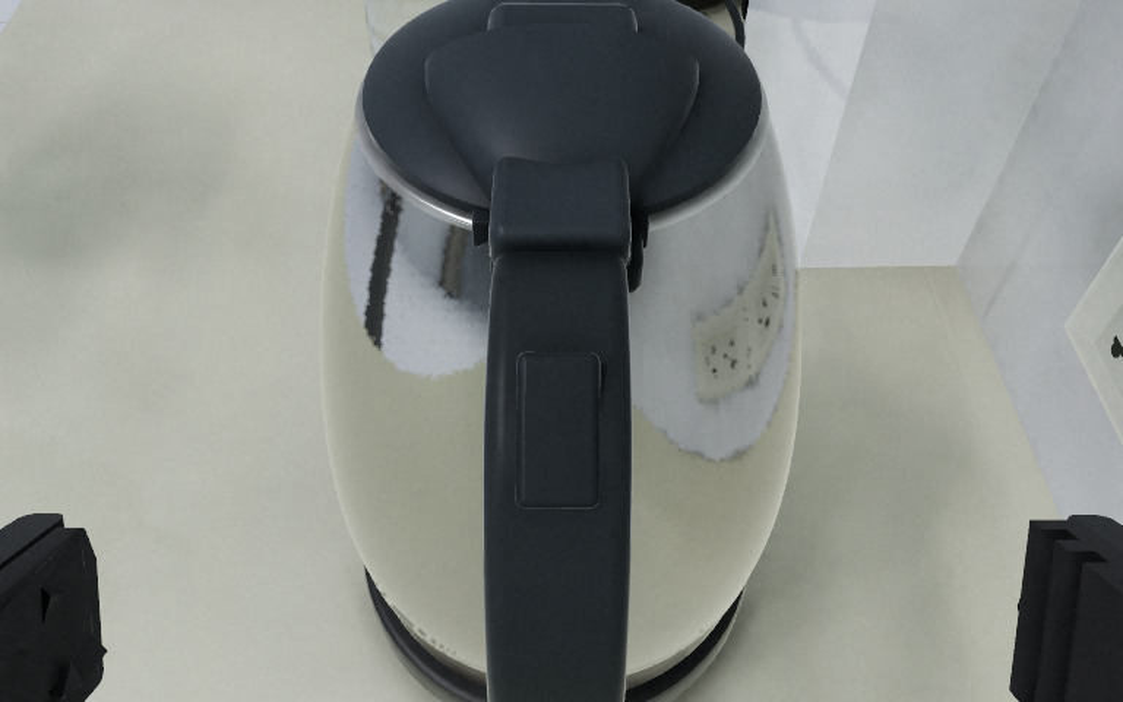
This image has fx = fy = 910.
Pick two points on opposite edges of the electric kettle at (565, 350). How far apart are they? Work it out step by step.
Actual span ≈ 12.6 cm
Edge pixels: (320, 350), (800, 350)
Span in pixels = 800 - 320 = 480 px
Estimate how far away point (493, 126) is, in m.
0.184
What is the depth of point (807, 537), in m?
0.387
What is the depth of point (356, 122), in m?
0.209
